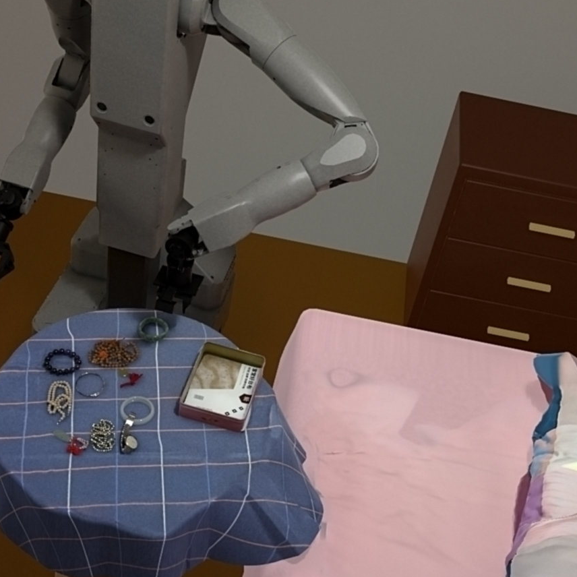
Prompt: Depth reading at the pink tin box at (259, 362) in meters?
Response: 2.42 meters

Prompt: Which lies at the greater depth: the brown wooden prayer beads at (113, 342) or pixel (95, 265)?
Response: pixel (95, 265)

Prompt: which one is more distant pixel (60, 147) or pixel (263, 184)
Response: pixel (60, 147)

